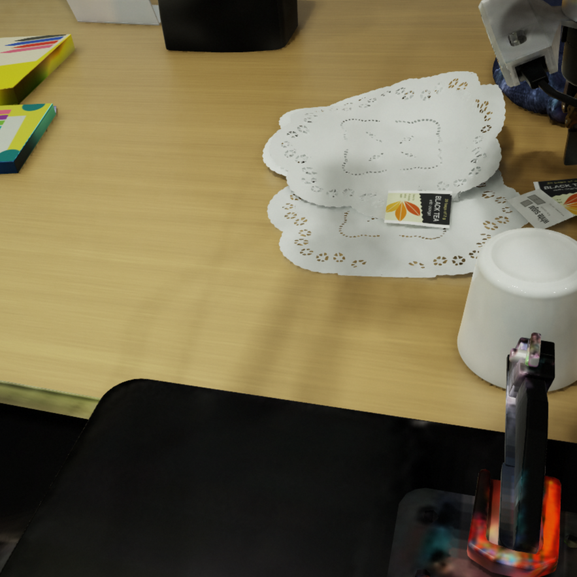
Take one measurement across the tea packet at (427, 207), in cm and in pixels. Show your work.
True size: about 6.0 cm
Edge pixels: (386, 204), (450, 209)
Size in pixels = sqrt((450 - 386)^2 + (209 - 204)^2) = 64 px
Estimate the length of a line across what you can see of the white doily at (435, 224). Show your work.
True size: about 22.8 cm
Edge pixels: (280, 238), (524, 217)
Size in pixels = sqrt((524 - 280)^2 + (238 - 217)^2) = 245 px
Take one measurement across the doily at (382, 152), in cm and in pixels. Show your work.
True size: about 22.7 cm
Edge pixels: (286, 177), (503, 121)
Size in pixels = sqrt((503 - 286)^2 + (177 - 121)^2) = 224 px
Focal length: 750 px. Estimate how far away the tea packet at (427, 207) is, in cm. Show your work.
Depth = focal length * true size / size in pixels = 750 * 6.0 / 64 = 70.3 cm
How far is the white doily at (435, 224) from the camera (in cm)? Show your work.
Depth = focal length * true size / size in pixels = 750 * 22.8 / 245 = 69.8 cm
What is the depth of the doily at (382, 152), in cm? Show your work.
Depth = focal length * true size / size in pixels = 750 * 22.7 / 224 = 76.0 cm
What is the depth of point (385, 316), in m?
0.62
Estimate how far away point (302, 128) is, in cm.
84.6
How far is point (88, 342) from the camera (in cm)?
64.3
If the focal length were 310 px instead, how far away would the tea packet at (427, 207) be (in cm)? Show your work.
Depth = focal length * true size / size in pixels = 310 * 6.0 / 64 = 29.1 cm
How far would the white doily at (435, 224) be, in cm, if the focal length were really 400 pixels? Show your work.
Depth = focal length * true size / size in pixels = 400 * 22.8 / 245 = 37.2 cm
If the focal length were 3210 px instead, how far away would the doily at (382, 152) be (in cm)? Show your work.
Depth = focal length * true size / size in pixels = 3210 * 22.7 / 224 = 325.3 cm
